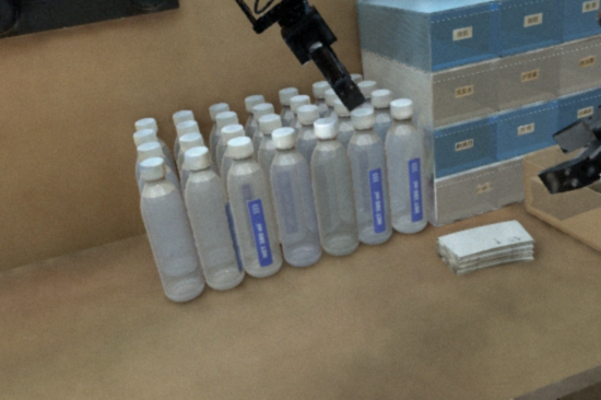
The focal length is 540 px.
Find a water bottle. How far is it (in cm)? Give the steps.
Location: (366, 191)
Opposite edges: (363, 127), (378, 243)
Size in the image = sqrt((378 - 363)**2 + (243 - 127)**2) = 117 px
Real size ~ 17.8 cm
Distance from the camera = focal length * real size / size in the image = 540 * 17.8 / 117 = 82.2 cm
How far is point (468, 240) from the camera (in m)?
0.747
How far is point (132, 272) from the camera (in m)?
0.833
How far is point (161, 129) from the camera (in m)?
0.889
